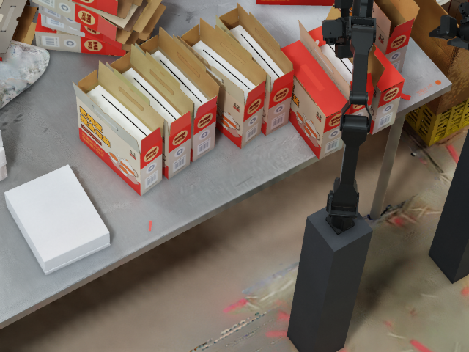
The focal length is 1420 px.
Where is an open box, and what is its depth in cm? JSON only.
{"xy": [247, 125], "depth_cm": 424.0}
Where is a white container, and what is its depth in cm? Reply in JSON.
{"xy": [77, 226], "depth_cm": 405.8}
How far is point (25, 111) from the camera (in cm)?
435.9
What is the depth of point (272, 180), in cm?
427.7
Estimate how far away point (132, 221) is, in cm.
416.5
